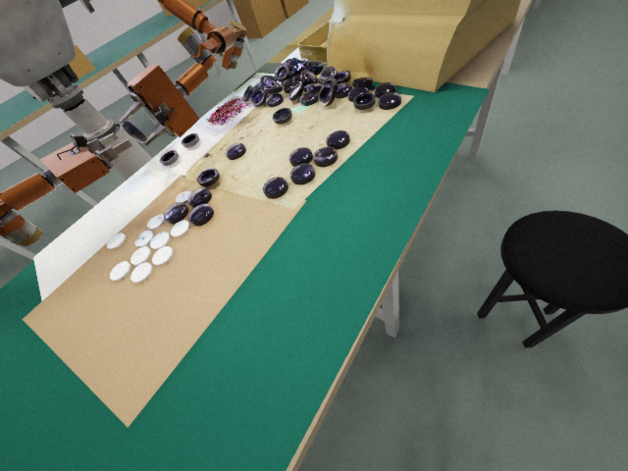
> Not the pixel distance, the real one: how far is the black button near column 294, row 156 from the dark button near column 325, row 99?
281 mm
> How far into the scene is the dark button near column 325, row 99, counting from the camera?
834 mm
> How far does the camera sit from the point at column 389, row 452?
897 mm
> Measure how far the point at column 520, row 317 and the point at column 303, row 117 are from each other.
1098 mm
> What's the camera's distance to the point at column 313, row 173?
641 mm
